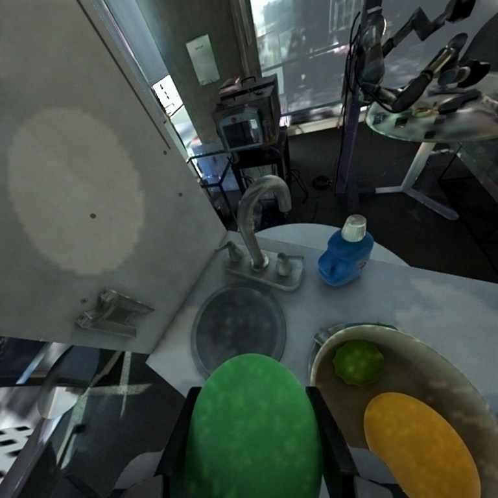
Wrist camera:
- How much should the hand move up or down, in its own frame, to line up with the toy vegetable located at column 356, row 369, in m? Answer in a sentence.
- The up/down offset of the toy vegetable located at column 356, row 369 from the tool axis, in the tool frame, is 0.040 m down.
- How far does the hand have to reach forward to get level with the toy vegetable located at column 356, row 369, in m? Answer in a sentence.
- I'd say 0.069 m.
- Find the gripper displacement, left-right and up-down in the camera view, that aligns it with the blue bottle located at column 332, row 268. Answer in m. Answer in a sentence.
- Go 0.119 m to the right and 0.048 m up.
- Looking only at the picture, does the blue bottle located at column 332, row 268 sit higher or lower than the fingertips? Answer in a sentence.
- The blue bottle located at column 332, row 268 is higher in the picture.
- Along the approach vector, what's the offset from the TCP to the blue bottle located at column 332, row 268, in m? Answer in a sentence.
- That'd be 0.152 m.
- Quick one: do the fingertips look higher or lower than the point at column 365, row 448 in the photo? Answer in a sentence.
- The fingertips are higher in the photo.
